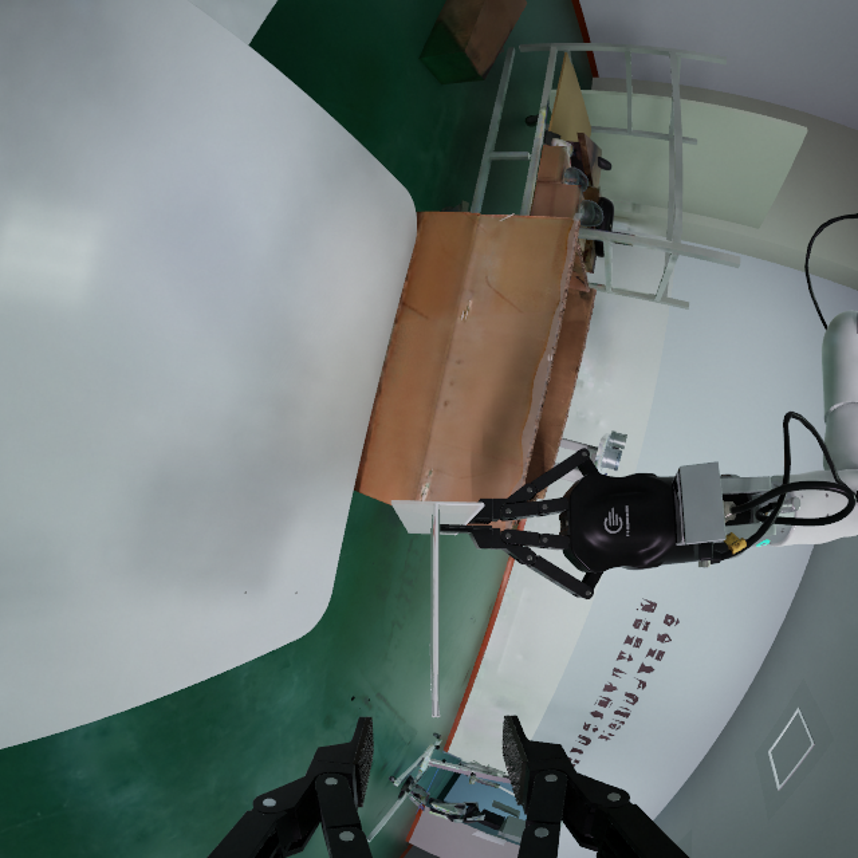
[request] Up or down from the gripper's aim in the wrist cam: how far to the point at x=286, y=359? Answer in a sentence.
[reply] For the arm to point straight at the point at x=286, y=359, its up/down shift in the gripper's own frame is 225 mm up.
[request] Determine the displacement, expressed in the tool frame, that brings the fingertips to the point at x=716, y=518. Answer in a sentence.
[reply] The TCP reaches the point at x=716, y=518 after a tool-frame translation of 156 mm right, 84 mm up and 38 mm forward.
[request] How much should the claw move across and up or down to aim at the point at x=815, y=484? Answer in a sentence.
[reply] To center the point at x=815, y=484 on the tool axis, the gripper moves 219 mm right and 98 mm up.
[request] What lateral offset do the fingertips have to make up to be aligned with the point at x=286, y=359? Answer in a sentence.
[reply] The side offset from the fingertips to the point at x=286, y=359 works out to 139 mm left.
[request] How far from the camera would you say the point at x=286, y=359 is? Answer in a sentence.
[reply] In camera coordinates, the point at x=286, y=359 has a depth of 392 mm.
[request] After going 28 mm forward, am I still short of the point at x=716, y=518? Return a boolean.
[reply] true
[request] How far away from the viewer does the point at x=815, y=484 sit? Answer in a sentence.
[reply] From the viewpoint of this photo, the point at x=815, y=484 is 178 mm away.
